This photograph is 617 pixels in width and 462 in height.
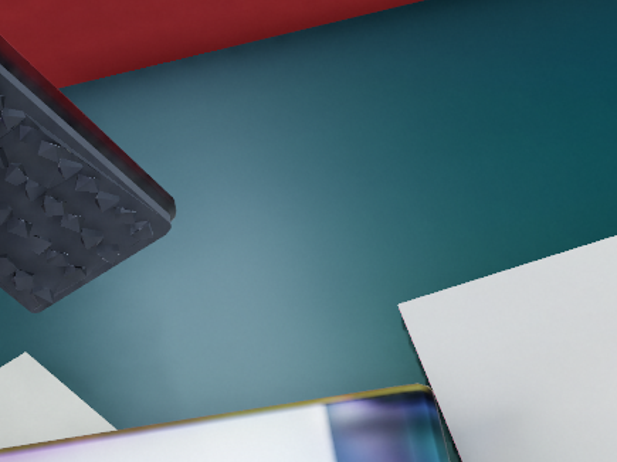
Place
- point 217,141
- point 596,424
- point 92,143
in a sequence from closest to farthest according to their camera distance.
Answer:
1. point 92,143
2. point 596,424
3. point 217,141

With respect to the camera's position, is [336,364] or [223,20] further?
[223,20]

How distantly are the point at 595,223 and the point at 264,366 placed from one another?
0.058 meters

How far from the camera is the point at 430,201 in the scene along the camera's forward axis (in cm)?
45.7

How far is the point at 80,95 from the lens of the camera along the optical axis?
48.1 centimetres

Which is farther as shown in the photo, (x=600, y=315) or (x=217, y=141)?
(x=217, y=141)

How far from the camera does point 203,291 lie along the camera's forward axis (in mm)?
446

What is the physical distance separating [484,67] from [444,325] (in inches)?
2.42

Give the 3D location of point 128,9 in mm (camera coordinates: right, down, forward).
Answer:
(-30, -37, 477)

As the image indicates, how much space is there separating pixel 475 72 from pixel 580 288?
5.5 centimetres

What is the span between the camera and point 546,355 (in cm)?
42.8

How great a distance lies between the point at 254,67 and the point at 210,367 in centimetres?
6.8

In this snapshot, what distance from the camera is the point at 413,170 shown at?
18.19 inches

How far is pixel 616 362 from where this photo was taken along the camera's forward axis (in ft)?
1.398

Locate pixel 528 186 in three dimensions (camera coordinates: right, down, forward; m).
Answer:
(0.035, -0.007, 0.457)

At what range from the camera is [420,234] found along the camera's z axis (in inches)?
17.77

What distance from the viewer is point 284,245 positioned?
45.2cm

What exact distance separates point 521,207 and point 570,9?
4.9 cm

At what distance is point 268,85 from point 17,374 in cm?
7.4

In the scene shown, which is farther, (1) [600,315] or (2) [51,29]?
(2) [51,29]

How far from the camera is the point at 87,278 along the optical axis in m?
0.402

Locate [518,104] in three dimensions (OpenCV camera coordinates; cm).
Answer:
(3.4, -2.1, 47.1)

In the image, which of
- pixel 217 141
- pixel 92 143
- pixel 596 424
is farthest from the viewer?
pixel 217 141
